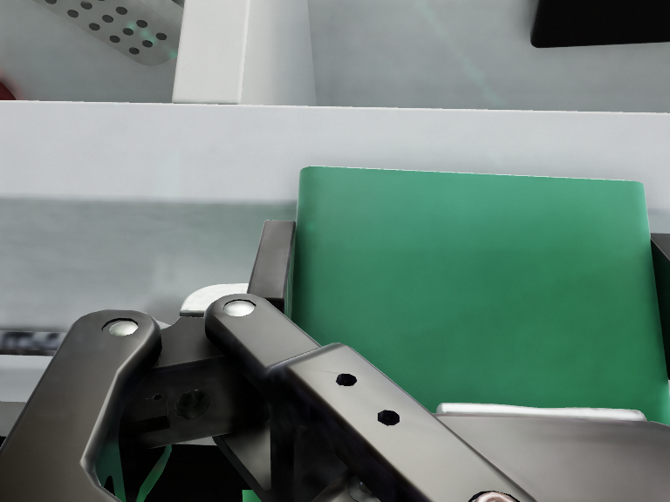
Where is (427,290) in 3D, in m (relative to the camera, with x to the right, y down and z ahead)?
(0.019, 0.008, 0.148)

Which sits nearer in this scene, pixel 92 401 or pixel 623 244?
pixel 92 401

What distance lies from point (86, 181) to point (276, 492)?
112mm

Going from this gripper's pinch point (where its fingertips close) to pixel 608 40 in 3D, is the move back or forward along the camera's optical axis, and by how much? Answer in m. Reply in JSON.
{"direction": "forward", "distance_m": 0.242}

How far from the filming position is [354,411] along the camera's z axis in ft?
0.289

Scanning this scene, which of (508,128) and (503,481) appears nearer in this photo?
(503,481)

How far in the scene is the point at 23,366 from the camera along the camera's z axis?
0.440m

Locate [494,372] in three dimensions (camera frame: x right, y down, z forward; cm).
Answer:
(3.2, 2.4, 14.3)

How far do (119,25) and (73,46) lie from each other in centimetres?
7.1

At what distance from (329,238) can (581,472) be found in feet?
0.250

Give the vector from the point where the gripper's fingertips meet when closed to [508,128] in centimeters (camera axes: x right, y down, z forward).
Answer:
(1.6, -3.1, 1.8)

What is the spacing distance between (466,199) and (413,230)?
0.55 inches

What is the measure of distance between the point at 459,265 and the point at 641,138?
7.5 cm

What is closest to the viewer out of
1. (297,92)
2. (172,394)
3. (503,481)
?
(503,481)

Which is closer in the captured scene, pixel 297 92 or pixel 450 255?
pixel 450 255

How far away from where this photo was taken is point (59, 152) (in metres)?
0.191

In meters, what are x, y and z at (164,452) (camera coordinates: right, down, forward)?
(-0.029, 0.034, 0.119)

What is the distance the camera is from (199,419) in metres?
0.118

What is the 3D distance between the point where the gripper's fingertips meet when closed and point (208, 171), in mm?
68

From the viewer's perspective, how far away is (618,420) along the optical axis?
99 mm

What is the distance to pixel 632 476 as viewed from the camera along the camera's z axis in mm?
89

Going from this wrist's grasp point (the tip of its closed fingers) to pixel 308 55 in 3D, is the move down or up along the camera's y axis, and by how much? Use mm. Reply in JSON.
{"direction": "up", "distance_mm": 117}

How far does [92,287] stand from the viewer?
10.44 inches

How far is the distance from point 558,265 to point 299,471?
77mm

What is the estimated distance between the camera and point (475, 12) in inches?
16.31

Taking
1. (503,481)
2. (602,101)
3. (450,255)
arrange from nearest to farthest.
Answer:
(503,481), (450,255), (602,101)

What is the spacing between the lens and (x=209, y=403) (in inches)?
4.62
